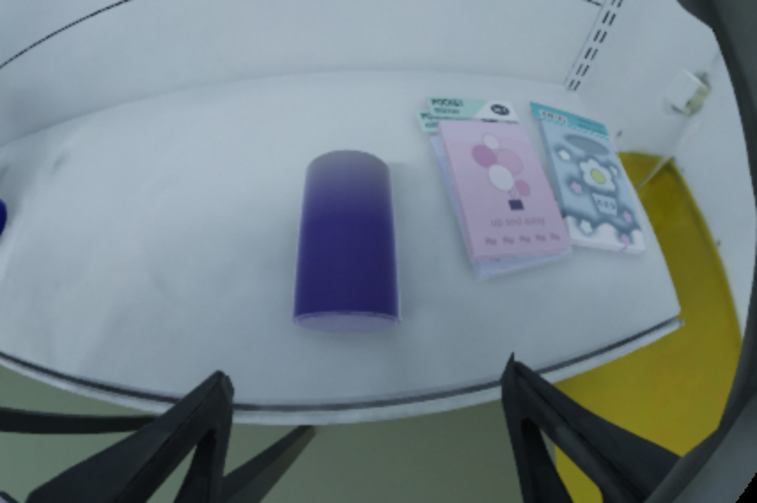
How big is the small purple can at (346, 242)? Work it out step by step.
Real span ≈ 9.3 cm
Edge pixels: (346, 150), (346, 332)
Span in the image = 332 - 150 = 182 px
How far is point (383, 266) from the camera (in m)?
0.14
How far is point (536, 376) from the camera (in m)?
0.08
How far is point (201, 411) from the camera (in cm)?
6.8
